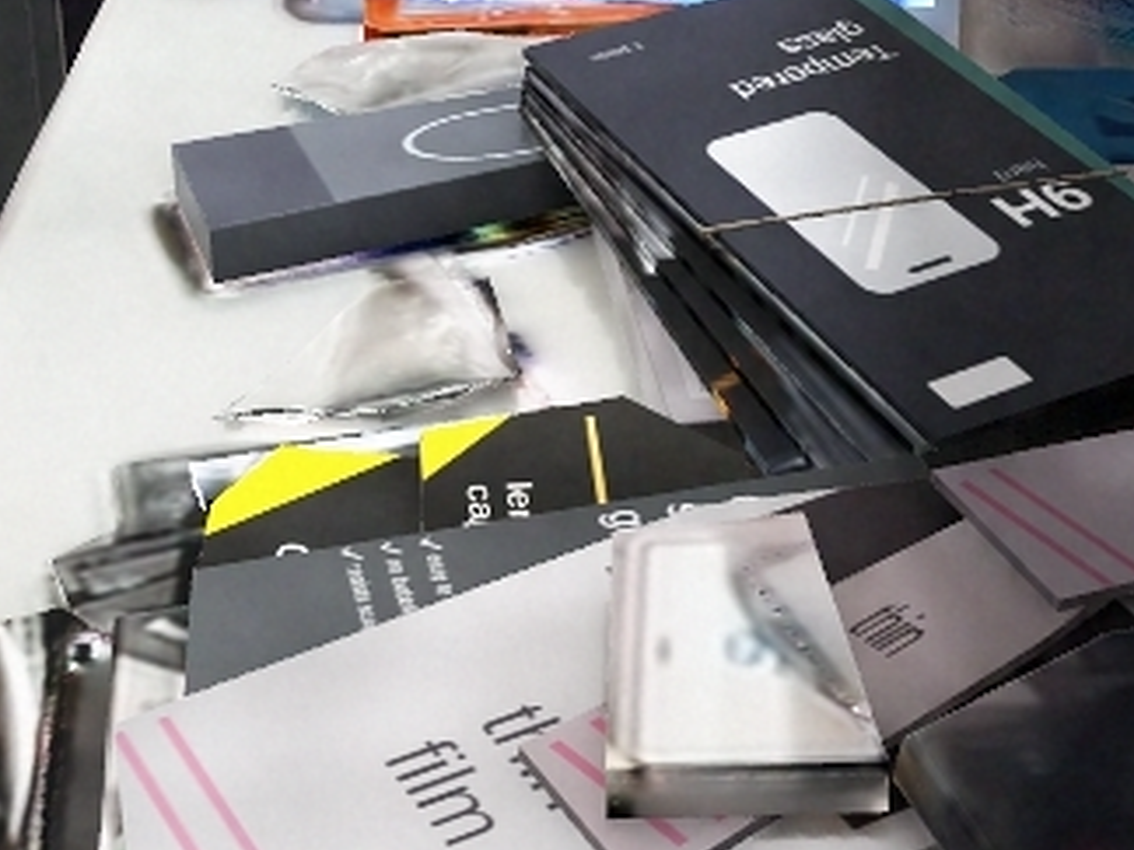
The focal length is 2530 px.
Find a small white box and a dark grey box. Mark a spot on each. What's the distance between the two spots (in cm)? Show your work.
Small white box: pixel (740, 599), depth ≈ 44.2 cm
Dark grey box: pixel (316, 190), depth ≈ 63.3 cm
Gap in the image plane ≈ 12.9 cm
Depth gap = 63.3 - 44.2 = 19.1 cm
Distance = √(gap in the image plane² + depth gap²) = √(12.9² + 19.1²) = 23.0 cm
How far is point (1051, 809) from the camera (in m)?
0.398
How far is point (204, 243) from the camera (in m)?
0.627
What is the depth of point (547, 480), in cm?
52.5
